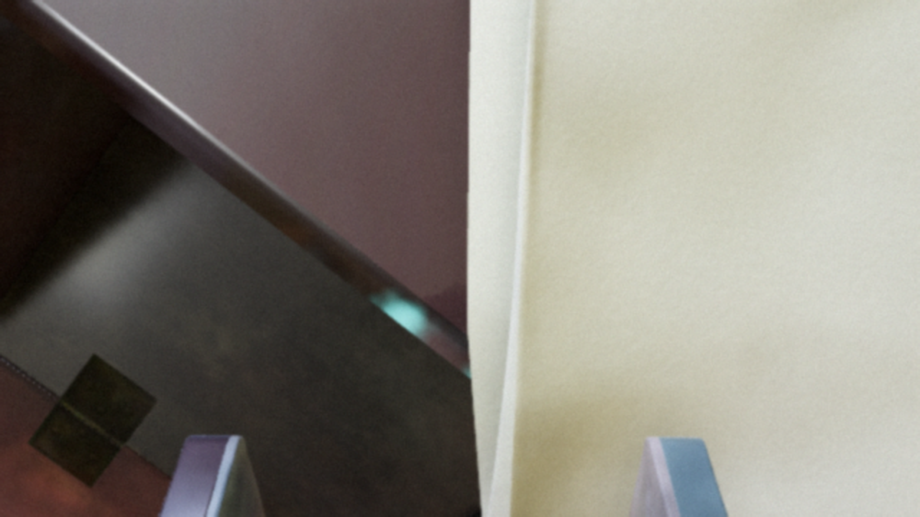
What's the lateral misalignment of the surface at (674, 431) relative to the jaws? (in centimeters)
Answer:
4.0 centimeters to the right to line up with the surface at (674, 431).
Determine the left-right offset of the surface at (762, 122) from the fingertips. (in centimeters)
Answer:
It's 5.0 centimeters to the right.
Would you say the surface at (871, 128) is less than 5 centimeters from the gripper's fingertips? Reply YES or NO.
Answer:
NO
How far forward along the gripper's axis does the surface at (674, 431) sit relative to the gripper's fingertips? (in centimeters)
Answer:
Looks like 1.9 centimeters.
